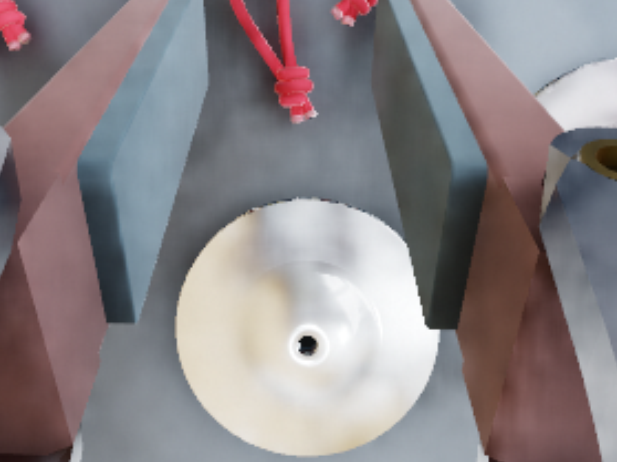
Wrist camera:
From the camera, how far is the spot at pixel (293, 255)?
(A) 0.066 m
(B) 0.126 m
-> B
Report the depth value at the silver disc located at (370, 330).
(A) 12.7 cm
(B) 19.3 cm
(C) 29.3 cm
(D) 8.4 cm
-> A
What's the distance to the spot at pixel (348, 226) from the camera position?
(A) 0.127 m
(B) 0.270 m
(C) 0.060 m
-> A
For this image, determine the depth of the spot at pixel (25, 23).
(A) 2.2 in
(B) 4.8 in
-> B
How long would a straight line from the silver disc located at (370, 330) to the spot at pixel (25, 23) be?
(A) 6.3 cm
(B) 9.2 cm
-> B
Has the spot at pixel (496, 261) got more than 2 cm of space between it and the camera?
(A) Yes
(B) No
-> A
